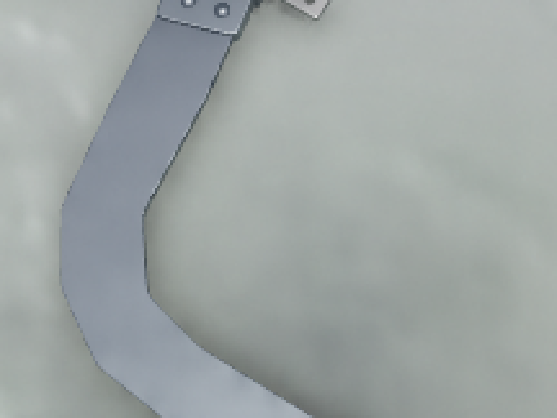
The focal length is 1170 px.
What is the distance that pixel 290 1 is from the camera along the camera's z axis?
0.270 m

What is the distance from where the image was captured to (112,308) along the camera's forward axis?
0.256 meters

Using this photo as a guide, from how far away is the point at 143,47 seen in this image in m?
0.270

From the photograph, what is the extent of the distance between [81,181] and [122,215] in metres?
0.012

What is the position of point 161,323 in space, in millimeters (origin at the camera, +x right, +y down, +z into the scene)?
(-25, 25, 255)

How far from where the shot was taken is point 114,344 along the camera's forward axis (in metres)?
0.255

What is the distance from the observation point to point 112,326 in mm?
256

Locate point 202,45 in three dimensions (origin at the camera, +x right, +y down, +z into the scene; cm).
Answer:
(-1.7, -3.7, 26.9)

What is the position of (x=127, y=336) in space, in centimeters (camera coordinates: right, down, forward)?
(-3.2, 2.7, 25.5)

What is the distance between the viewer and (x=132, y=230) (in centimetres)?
26.0

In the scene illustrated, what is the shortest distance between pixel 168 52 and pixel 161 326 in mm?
62

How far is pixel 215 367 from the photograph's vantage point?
252mm

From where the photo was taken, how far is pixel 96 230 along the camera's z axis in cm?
26.1

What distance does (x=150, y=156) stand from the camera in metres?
0.264
